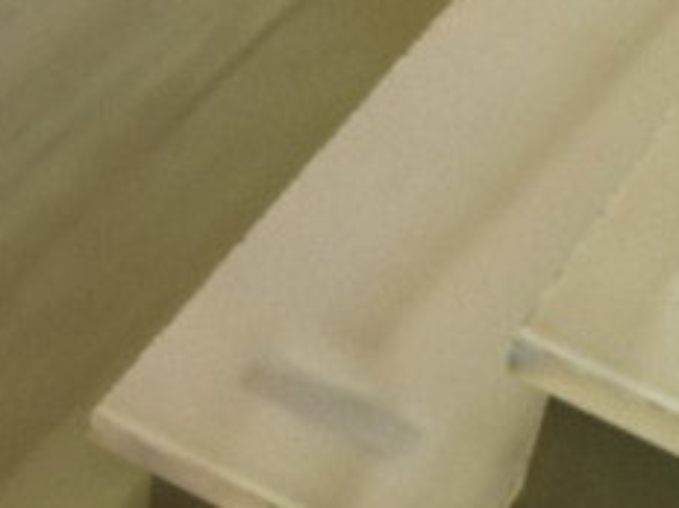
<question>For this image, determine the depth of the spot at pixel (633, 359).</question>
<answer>The camera is 26.6 cm from the spot at pixel (633, 359).</answer>
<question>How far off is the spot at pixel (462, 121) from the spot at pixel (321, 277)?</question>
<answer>Straight line: 5.0 cm.</answer>
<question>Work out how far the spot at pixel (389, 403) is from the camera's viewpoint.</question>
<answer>About 33.5 cm from the camera.</answer>
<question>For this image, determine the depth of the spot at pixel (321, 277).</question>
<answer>Maybe 35.2 cm.</answer>
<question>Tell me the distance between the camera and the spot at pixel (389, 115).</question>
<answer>Around 38.2 cm.</answer>
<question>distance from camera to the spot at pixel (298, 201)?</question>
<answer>Roughly 36.4 cm.</answer>
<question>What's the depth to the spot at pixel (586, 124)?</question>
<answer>Around 38.7 cm.</answer>
